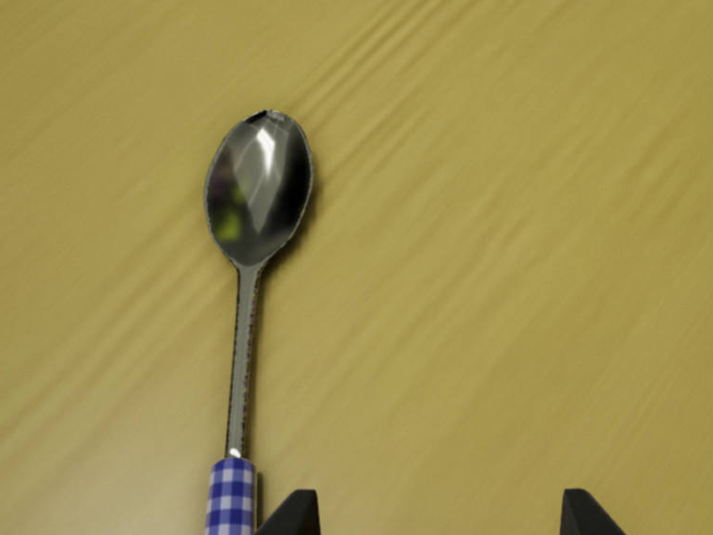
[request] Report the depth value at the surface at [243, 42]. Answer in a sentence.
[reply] Its depth is about 26.1 cm.
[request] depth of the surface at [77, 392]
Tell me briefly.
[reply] Maybe 21.2 cm.
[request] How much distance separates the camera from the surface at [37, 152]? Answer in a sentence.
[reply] The depth is 24.7 cm.
